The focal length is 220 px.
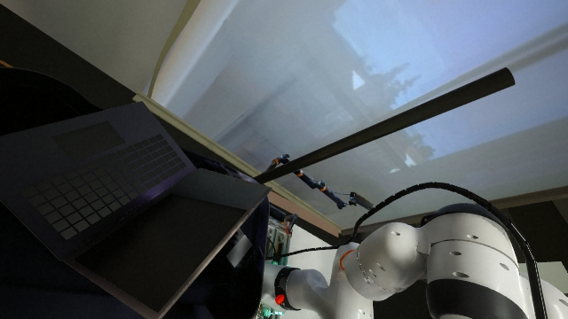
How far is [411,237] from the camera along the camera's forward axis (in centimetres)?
38.3

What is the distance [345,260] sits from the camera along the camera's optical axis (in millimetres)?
536

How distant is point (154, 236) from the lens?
388 millimetres

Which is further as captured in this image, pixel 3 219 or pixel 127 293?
pixel 3 219

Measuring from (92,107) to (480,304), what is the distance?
761mm

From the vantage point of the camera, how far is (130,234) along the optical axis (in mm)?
393

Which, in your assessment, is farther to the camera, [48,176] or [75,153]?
[75,153]

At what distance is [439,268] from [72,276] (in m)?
0.585

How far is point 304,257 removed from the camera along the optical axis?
105.4cm

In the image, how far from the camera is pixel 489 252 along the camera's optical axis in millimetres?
310

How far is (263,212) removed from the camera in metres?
0.690

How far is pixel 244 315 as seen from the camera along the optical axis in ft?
1.699

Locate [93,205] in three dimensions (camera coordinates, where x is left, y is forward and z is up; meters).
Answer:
(0.355, 0.409, -0.085)

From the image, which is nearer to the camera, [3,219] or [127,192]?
[3,219]

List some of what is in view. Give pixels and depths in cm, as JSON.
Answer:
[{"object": "laptop", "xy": [59, 173], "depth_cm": 39.5}]

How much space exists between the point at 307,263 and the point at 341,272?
515 mm

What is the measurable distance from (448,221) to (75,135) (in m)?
0.711

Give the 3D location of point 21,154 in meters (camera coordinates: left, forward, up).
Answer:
(0.443, 0.371, 0.008)
